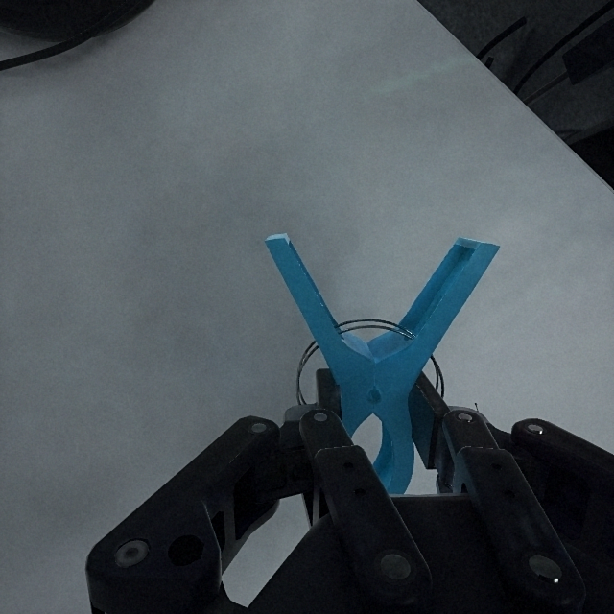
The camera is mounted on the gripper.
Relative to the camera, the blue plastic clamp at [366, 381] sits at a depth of 15 centimeters.
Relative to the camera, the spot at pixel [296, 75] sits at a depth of 23 centimeters.
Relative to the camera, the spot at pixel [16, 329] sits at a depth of 24 centimeters.
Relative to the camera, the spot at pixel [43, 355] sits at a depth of 24 centimeters.
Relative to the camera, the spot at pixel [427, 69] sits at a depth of 23 centimeters.
